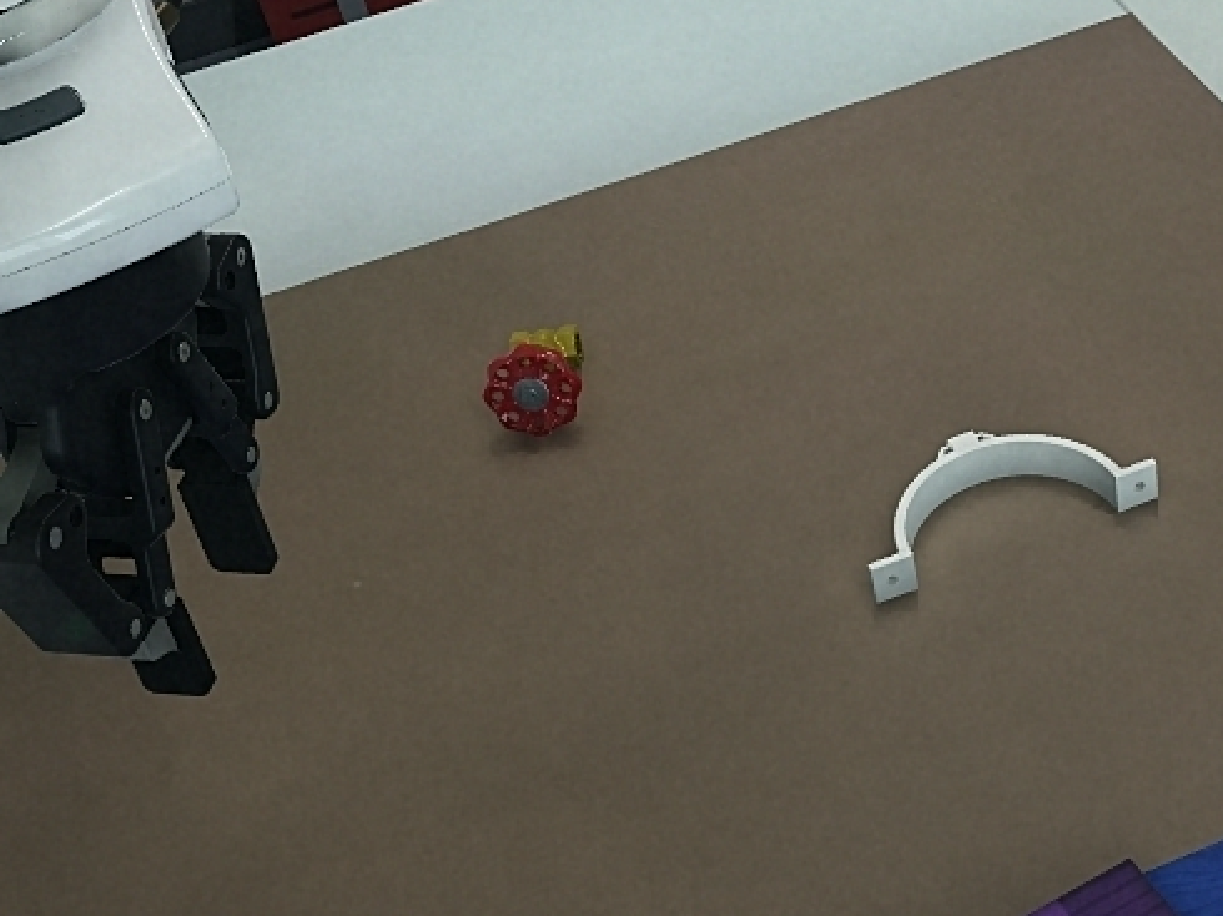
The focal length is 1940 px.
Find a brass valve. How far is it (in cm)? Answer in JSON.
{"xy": [527, 355], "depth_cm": 106.2}
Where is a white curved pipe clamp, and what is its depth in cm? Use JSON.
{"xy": [969, 465], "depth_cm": 99.6}
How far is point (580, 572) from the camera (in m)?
1.005
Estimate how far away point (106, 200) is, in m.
0.418
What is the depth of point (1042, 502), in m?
0.989
